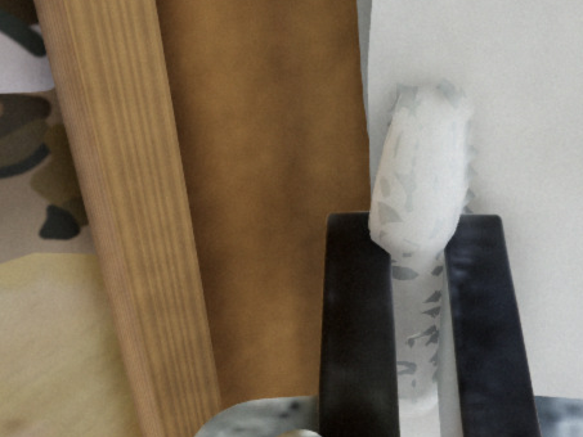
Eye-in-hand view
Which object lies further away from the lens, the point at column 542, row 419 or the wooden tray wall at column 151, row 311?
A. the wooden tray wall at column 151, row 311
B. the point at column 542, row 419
A.
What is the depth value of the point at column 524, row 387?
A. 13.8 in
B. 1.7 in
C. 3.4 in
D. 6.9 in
C.
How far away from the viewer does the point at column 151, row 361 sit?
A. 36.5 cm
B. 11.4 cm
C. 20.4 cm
B.
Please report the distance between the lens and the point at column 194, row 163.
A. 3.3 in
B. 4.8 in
B.
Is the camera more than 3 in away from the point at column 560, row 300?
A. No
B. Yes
B.
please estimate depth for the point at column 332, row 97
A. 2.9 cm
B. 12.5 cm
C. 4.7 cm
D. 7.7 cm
B.
